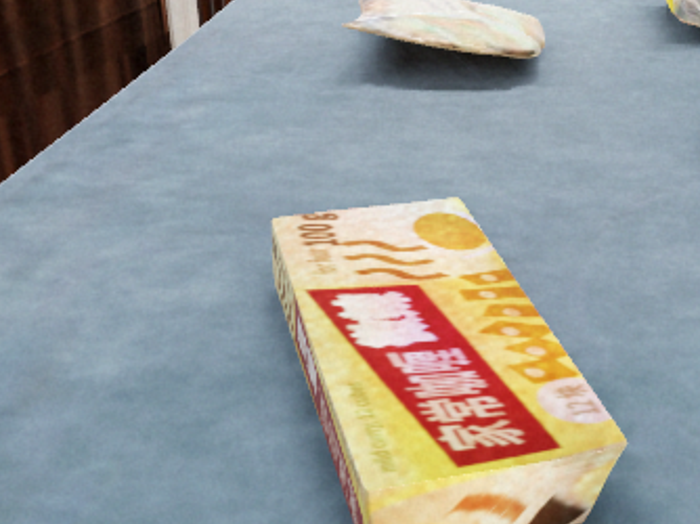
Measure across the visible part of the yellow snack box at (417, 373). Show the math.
True span ≈ 7.1 cm
Edge pixels: (316, 407), (551, 330)
Apparent span = √((551 − 316)² + (407 − 330)²) = 247 px
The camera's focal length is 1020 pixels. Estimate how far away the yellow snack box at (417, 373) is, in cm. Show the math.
Distance = focal length × true span ÷ apparent span = 1020 × 7.1 ÷ 247 = 29.3 cm
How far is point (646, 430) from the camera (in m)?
0.300
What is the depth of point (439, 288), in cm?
32.7
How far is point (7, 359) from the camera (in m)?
0.337
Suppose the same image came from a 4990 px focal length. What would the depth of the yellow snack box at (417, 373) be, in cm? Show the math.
Distance = focal length × true span ÷ apparent span = 4990 × 7.1 ÷ 247 = 143.4 cm
